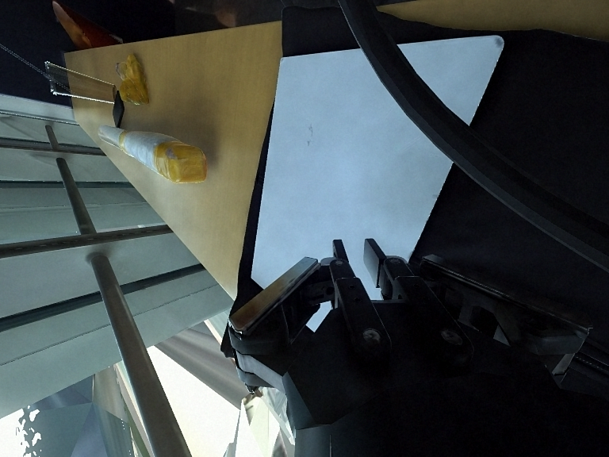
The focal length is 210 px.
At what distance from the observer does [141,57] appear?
1.840 ft

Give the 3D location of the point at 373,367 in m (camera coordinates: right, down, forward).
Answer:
(0.022, 0.044, 0.065)

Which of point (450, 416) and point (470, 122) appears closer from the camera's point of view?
point (450, 416)

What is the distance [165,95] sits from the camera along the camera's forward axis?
0.499m

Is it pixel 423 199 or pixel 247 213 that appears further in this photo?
pixel 247 213

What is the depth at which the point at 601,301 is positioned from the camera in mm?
115

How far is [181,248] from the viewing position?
0.729 metres

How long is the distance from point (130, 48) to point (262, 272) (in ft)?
2.608

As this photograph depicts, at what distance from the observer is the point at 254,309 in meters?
0.083

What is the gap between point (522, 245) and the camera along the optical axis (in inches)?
5.21

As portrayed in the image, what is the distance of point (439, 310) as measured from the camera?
0.255ft

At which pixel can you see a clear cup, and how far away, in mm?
(61, 78), 661 mm

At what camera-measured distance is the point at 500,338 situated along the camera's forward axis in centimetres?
8.4

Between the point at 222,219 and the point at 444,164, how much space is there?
37.4 cm

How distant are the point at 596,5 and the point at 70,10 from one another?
2010 mm

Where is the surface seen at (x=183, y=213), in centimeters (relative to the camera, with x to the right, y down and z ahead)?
(-31.3, -3.8, 53.6)

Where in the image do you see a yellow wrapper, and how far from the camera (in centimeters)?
(138, 93), 57.1 centimeters

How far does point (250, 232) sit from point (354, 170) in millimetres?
213

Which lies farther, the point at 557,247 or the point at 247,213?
the point at 247,213
